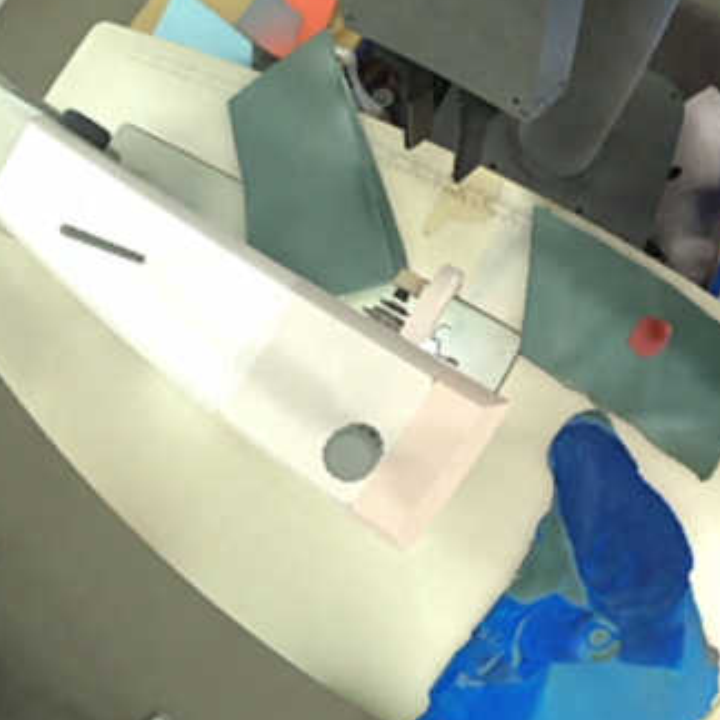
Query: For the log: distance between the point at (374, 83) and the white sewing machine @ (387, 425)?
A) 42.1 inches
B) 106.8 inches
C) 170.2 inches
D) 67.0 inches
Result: A) 42.1 inches
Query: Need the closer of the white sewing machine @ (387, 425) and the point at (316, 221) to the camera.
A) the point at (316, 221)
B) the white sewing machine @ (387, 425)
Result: B) the white sewing machine @ (387, 425)
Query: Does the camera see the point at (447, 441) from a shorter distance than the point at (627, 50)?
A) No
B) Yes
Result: B) Yes
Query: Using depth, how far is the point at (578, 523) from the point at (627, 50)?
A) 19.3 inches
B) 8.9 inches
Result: A) 19.3 inches
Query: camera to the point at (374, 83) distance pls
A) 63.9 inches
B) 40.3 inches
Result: B) 40.3 inches
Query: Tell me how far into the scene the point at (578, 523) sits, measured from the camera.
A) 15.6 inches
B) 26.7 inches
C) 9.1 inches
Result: A) 15.6 inches
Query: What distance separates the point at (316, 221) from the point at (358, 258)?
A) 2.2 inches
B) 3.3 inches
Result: A) 2.2 inches
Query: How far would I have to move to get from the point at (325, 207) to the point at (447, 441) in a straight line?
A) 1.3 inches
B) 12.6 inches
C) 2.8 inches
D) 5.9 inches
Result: B) 12.6 inches
